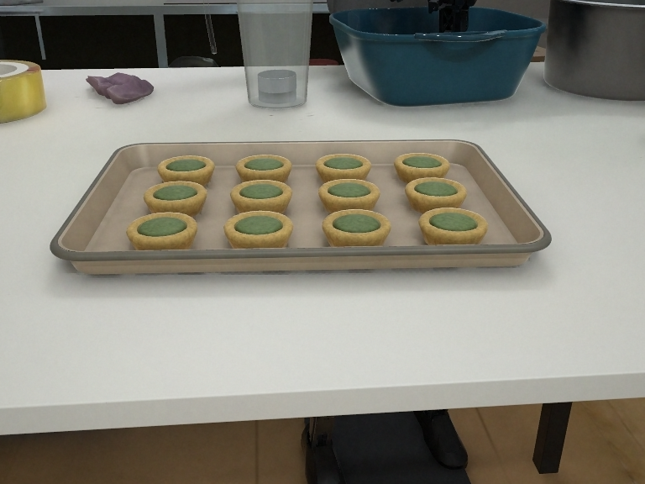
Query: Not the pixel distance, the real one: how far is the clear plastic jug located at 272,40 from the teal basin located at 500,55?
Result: They're about 27.0 centimetres apart.
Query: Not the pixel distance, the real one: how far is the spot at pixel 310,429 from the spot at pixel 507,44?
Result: They're about 87.0 centimetres apart.
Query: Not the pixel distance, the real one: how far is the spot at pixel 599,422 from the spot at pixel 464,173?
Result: They're about 112.4 centimetres apart.
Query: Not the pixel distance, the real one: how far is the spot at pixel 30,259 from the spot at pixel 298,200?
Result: They're about 21.0 centimetres apart.
